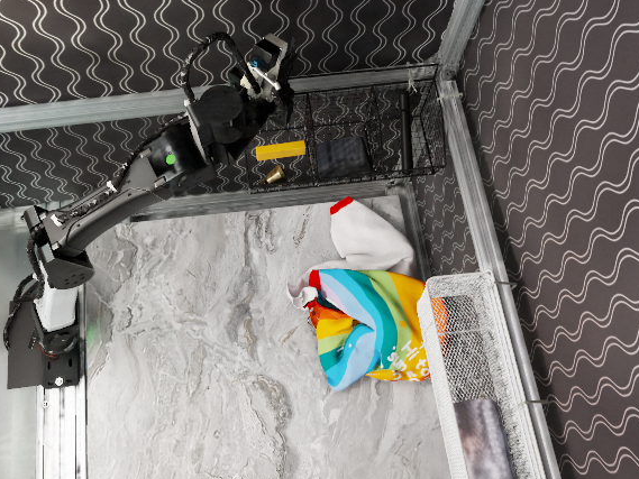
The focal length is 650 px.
A straight line from the point at column 361, row 408 to the colourful striped cloth seen at column 371, row 323 would be 0.6 feet long.
In this photo, of the colourful striped cloth seen at column 371, row 323 and the white mesh basket seen at column 422, row 306, the one closer to the camera is the white mesh basket.
Relative to the camera, the point at column 352, row 438 sits at a depth of 4.2 feet.
In this photo, of the point at column 286, row 136 and the point at column 340, row 89, the more distant one is the point at column 286, row 136.
The Euclidean distance from the large black wire basket seen at column 315, row 183 to the white mesh basket seen at column 422, row 306 measures 0.9 feet.
